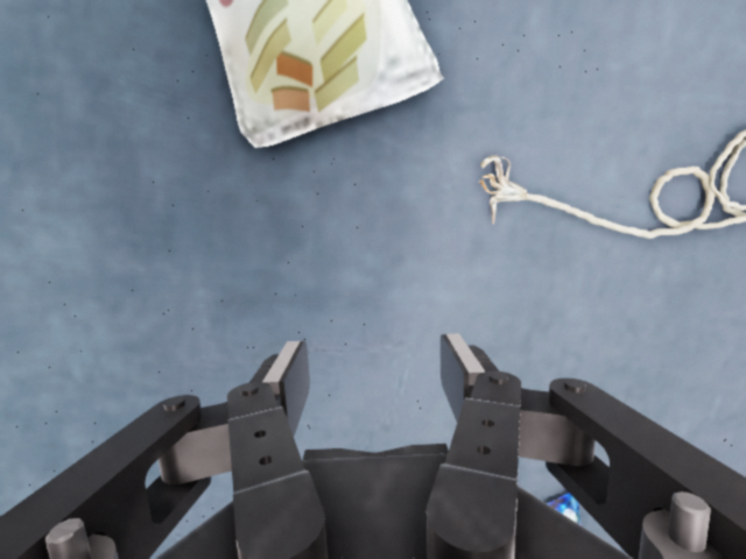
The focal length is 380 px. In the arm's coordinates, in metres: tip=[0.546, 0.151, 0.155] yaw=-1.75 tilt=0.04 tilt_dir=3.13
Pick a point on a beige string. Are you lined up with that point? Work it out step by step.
Beige string: at (507, 189)
Spot straight below the gripper: (371, 293)
Error right in the picture ≈ 0.083 m
Error up in the picture ≈ 0.061 m
Picture right, in the arm's axes = (cos(yaw), sin(yaw)) = (cos(-1.75), sin(-1.75)) = (-0.178, -0.984)
Picture up, in the arm's axes = (-sin(yaw), cos(yaw)) = (0.984, -0.178)
Move = error right × picture right + error up × picture up = 0.083 × (-0.178, -0.984) + 0.061 × (0.984, -0.178) = (0.045, -0.093) m
Goal = tip + move = (0.546, 0.151) + (0.045, -0.093) = (0.591, 0.058) m
Length of the move = √(0.045² + (-0.093)²) = 0.103 m
Lined up (within 0.02 m)? 0.103 ≥ 0.02, so no
